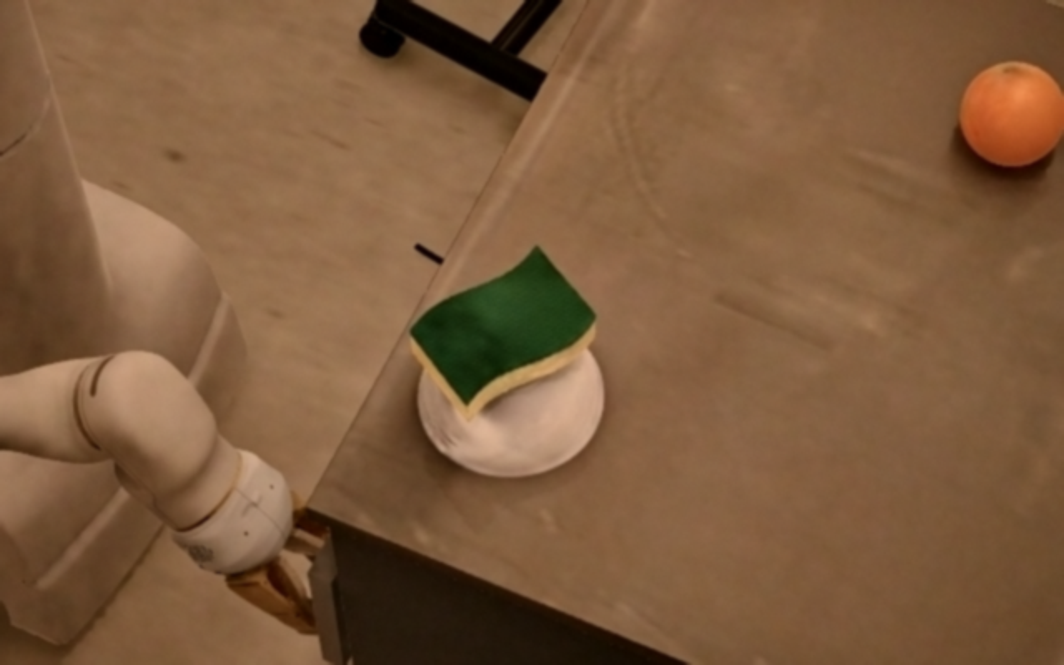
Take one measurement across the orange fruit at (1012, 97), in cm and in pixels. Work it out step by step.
Physical size ≈ 7.4 cm
Edge pixels: (1012, 61), (1012, 165)
Apparent size = 165 - 61 = 104 px
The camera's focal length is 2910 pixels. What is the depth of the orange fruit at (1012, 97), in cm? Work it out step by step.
Distance = focal length · physical size / apparent size = 2910 · 7.4 / 104 = 207.1 cm
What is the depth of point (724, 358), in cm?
202.5
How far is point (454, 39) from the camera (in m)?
3.115
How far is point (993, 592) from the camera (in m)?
1.930
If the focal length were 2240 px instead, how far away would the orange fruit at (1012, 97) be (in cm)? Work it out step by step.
Distance = focal length · physical size / apparent size = 2240 · 7.4 / 104 = 159.4 cm
